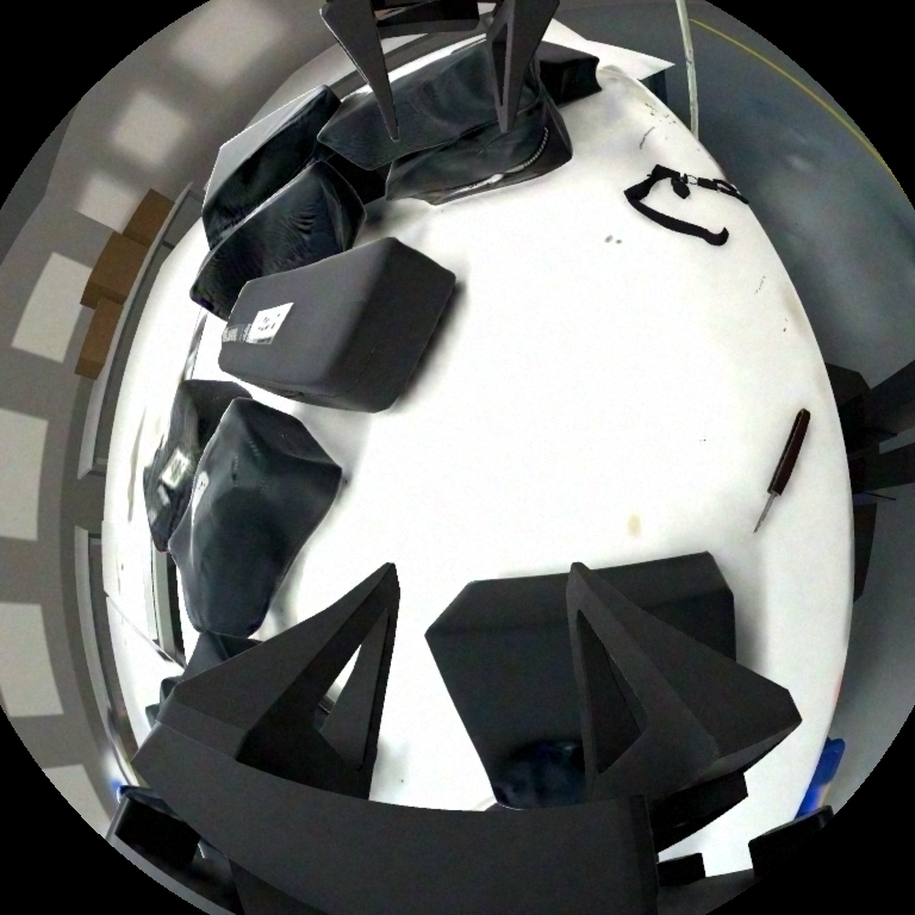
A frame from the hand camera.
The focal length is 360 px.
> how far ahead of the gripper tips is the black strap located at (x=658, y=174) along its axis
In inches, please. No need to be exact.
12
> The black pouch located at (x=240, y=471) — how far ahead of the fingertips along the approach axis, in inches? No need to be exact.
6
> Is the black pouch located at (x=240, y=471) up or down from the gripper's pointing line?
down
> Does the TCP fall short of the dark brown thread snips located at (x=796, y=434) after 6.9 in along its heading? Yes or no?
no
